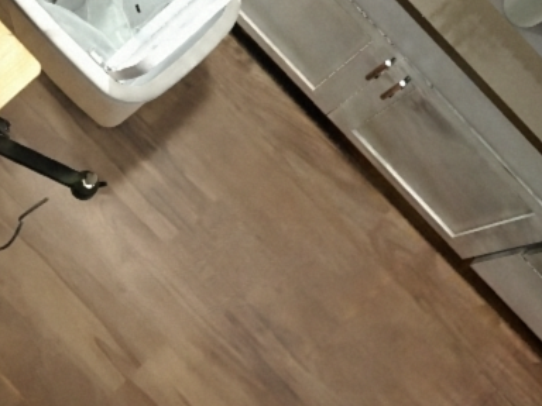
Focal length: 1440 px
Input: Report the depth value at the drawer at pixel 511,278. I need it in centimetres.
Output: 285
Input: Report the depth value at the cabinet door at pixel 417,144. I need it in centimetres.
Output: 270
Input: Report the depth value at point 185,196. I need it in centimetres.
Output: 302
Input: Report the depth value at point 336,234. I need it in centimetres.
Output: 307
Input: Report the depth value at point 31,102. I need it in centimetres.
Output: 298
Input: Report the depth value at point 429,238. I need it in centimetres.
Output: 311
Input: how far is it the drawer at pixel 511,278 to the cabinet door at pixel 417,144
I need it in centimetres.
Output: 36
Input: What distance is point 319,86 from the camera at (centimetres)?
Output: 286
